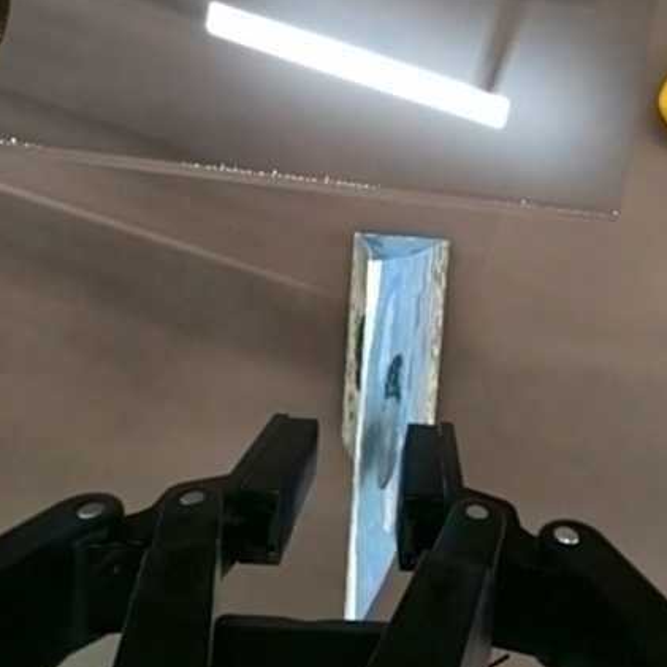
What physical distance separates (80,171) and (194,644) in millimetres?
297

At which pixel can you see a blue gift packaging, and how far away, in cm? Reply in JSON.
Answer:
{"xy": [407, 362], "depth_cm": 19.1}

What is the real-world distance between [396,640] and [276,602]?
31.2 centimetres

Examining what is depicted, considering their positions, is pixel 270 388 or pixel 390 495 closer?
pixel 390 495

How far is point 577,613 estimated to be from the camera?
0.304 ft

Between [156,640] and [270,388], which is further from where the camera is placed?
[270,388]

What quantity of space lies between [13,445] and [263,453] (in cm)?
27.3

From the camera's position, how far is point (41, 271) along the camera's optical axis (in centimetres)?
32.8

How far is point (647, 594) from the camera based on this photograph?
3.33 inches

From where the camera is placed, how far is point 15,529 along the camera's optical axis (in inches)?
4.35

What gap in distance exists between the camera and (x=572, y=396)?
0.963ft

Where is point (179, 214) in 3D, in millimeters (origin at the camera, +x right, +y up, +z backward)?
(-87, 73, -306)

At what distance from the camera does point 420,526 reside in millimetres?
129

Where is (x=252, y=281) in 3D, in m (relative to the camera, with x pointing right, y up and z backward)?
(-0.045, 0.035, -0.308)

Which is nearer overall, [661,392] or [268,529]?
[268,529]

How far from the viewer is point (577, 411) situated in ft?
0.969

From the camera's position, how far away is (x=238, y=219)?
0.301 metres

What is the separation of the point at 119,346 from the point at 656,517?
1.153 ft
